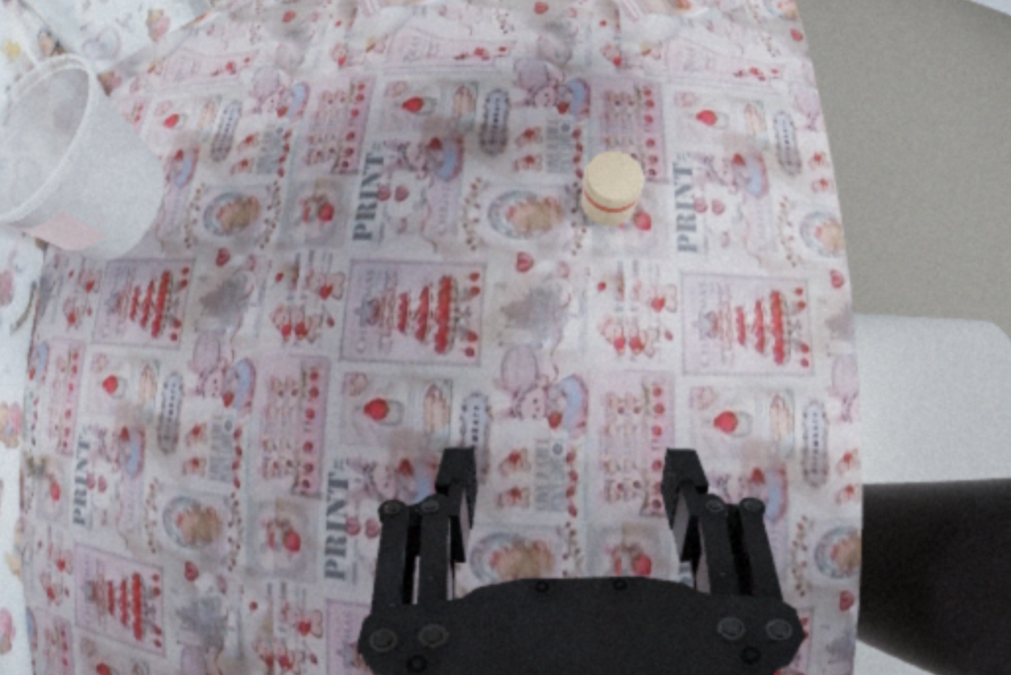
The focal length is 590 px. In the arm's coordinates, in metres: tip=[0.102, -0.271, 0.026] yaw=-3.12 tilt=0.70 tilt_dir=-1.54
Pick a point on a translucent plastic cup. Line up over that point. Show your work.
Translucent plastic cup: at (69, 160)
Spot straight below the gripper: (558, 467)
Error right in the image ≈ -0.248 m
Error up in the image ≈ 0.128 m
Image right, in the arm's axes = (cos(yaw), sin(yaw)) = (cos(-3.12), sin(-3.12)) = (-1.000, -0.022)
Image up, in the arm's axes = (-sin(yaw), cos(yaw)) = (0.022, -1.000)
Move = error right * image right + error up * image up = -0.248 * (-1.000, -0.022) + 0.128 * (0.022, -1.000) = (0.251, -0.123) m
New position = tip + move = (0.102, -0.271) + (0.251, -0.123) = (0.353, -0.394) m
Length of the move = sqrt(0.251^2 + (-0.123)^2) = 0.280 m
Lined up already (within 0.02 m)? 0.280 >= 0.02, so no
